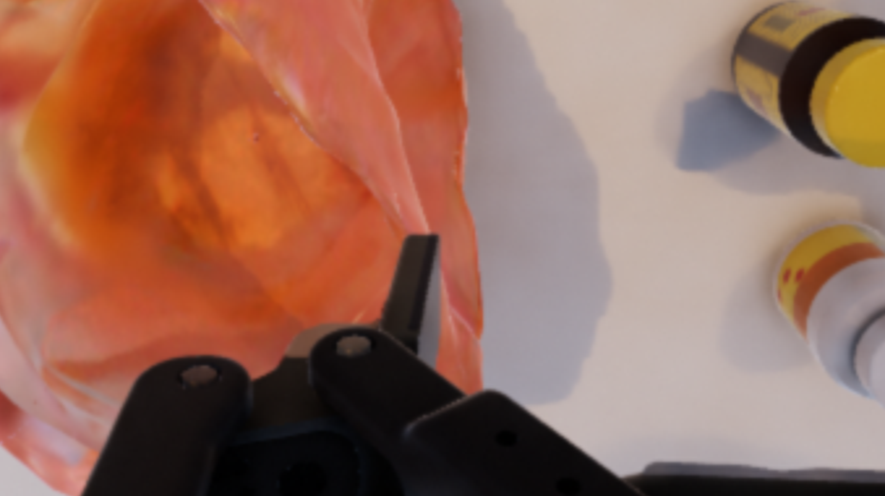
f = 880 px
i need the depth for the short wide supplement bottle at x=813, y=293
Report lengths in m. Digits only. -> 0.369
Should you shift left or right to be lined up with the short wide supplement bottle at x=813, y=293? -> right
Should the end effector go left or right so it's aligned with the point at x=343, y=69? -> left
